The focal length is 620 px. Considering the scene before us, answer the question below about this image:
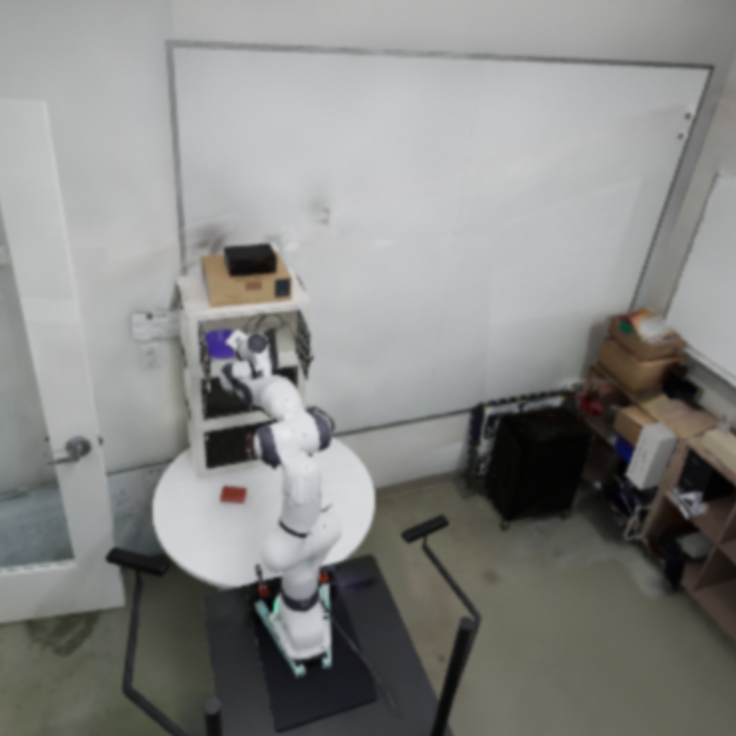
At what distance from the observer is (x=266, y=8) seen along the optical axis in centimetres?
203.7

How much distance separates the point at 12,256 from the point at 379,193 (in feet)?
4.572

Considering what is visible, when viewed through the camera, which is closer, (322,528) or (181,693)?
(322,528)

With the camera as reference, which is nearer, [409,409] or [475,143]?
[475,143]

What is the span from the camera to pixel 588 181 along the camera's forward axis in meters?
2.936

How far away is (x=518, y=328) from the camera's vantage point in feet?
10.890

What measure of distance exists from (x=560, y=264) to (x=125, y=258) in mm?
2096

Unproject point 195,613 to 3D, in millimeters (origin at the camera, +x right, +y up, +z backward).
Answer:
(-807, -1143, -3009)

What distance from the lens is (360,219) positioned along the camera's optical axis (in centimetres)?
261.0

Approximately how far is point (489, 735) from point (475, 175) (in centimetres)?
235.7

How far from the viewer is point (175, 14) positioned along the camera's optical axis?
1953 millimetres

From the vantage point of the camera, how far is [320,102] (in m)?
2.270

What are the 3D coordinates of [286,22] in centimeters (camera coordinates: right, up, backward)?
(-28.5, 121.5, -208.4)

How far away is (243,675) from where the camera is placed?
6.380 feet

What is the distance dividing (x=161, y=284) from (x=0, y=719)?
1.825 m

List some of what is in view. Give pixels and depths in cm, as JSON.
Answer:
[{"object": "cardboard box", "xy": [217, 284], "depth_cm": 222.9}]

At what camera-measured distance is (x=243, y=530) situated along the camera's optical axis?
2.492 m

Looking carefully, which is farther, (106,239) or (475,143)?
(475,143)
